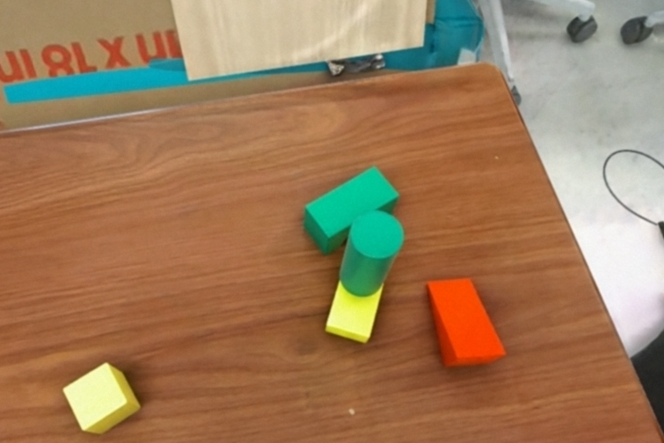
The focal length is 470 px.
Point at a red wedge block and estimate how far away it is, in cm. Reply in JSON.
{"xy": [472, 325], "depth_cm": 30.3}
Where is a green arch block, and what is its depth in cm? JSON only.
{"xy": [343, 208], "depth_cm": 32.2}
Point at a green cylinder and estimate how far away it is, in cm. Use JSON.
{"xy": [384, 243], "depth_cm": 26.0}
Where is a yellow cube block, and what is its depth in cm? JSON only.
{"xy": [90, 400], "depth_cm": 27.8}
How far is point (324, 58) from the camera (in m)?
0.427
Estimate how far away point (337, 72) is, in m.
0.431
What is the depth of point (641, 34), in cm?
133.9
